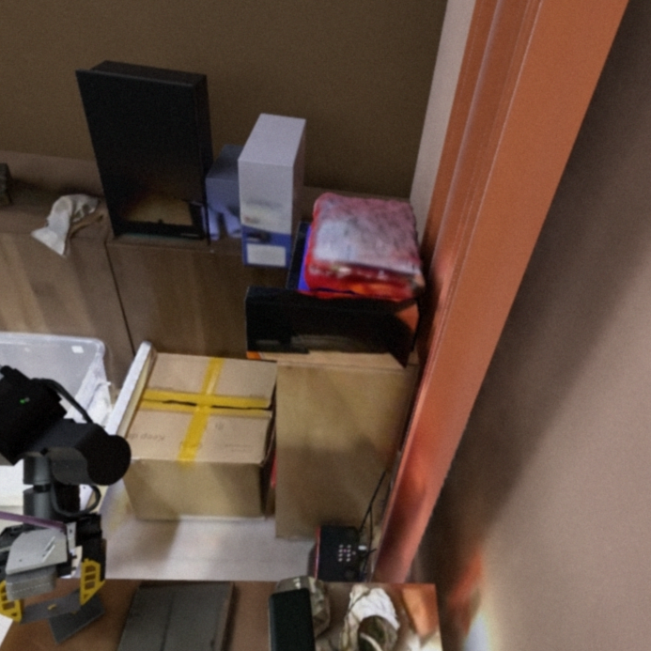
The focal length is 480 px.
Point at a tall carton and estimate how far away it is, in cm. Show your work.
Location: (270, 244)
Endpoints: (267, 269), (273, 115)
Size in the image = √((273 - 267)² + (269 - 115)²) = 154 px
True size ≈ 42.7 cm
Distance = focal length · true size / size in the image = 480 · 42.7 / 154 = 133.1 cm
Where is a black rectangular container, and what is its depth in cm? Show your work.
Location: (381, 327)
Endpoints: (245, 321), (414, 334)
Size in the image = √((414 - 245)² + (334 - 321)²) = 169 px
True size ≈ 31.5 cm
Distance = focal length · true size / size in the image = 480 · 31.5 / 169 = 89.5 cm
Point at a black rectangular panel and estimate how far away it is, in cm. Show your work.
Location: (162, 198)
Endpoints: (140, 64), (154, 241)
Size in the image = √((154 - 140)² + (241 - 64)²) = 178 px
True size ≈ 42.9 cm
Distance = focal length · true size / size in the image = 480 · 42.9 / 178 = 115.7 cm
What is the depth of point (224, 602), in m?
0.664
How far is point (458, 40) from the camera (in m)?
1.189
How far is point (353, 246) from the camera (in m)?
0.944
